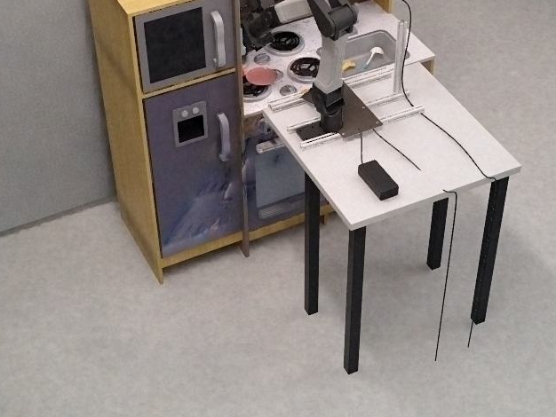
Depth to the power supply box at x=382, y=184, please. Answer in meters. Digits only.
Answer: 3.03
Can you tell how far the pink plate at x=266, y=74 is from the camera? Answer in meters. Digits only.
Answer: 3.53
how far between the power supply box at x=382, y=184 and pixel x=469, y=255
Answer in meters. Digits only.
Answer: 0.89
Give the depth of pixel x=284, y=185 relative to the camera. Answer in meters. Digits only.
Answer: 3.71
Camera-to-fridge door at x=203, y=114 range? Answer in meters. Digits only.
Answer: 3.35
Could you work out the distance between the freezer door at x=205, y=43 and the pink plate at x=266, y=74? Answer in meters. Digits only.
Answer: 0.38
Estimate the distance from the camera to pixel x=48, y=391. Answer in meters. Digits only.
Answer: 3.41
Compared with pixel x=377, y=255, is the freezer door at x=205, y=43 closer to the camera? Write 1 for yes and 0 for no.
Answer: 1
